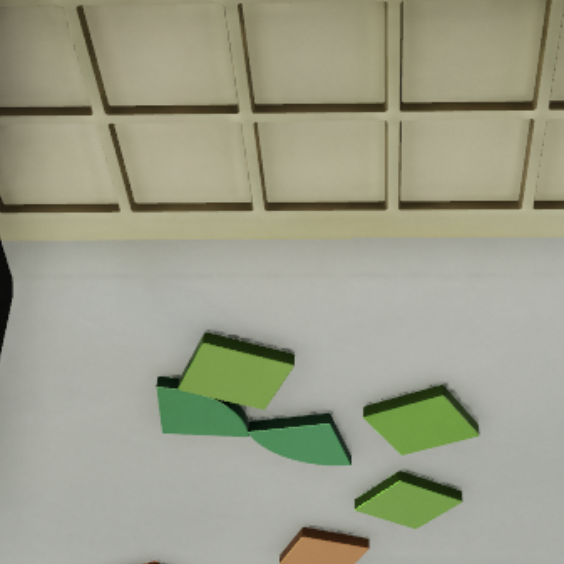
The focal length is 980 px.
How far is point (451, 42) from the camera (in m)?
0.185
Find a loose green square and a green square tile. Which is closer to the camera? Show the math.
Loose green square: at (409, 424), depth ≈ 28.7 cm
Green square tile: at (420, 494), depth ≈ 31.8 cm
Depths: 28.7 < 31.8
Closer: loose green square
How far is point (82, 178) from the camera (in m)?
0.213
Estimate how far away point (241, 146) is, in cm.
20.5
